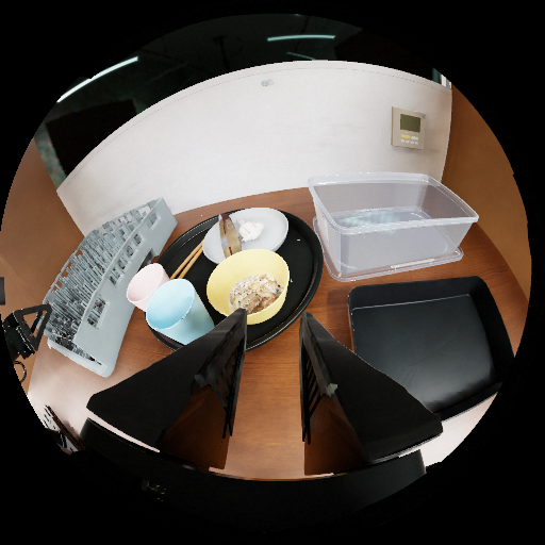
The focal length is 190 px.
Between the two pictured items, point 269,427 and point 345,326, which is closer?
point 269,427

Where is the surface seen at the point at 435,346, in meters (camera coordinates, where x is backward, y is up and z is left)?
(-0.179, -0.102, -0.226)

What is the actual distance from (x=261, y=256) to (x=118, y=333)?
0.324 m

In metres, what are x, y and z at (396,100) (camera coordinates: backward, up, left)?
(-0.288, 0.478, -0.345)

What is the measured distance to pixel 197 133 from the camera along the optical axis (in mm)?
399

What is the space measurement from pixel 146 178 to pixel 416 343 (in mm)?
795

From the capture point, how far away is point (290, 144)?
1.429 ft

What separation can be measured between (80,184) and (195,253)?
2.292ft

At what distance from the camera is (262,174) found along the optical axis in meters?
0.506

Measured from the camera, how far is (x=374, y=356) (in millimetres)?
200

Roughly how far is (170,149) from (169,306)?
475 mm

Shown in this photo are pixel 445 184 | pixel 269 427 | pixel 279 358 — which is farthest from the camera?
pixel 445 184

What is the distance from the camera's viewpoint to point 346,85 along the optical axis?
0.289 m

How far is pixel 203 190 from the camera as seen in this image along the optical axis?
538 mm

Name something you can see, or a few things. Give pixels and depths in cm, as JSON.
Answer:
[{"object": "pink cup", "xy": [158, 276], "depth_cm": 28.4}, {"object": "clear plastic bin", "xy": [359, 228], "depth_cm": 20.6}, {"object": "yellow bowl", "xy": [237, 261], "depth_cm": 30.5}, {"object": "clear lid", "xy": [363, 274], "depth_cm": 29.0}, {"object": "blue cup", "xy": [166, 304], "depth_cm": 24.0}, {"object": "crumpled white tissue", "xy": [245, 230], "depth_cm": 37.8}]

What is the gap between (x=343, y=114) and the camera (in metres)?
0.356

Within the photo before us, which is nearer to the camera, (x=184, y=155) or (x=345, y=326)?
(x=345, y=326)

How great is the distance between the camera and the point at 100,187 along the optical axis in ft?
1.534
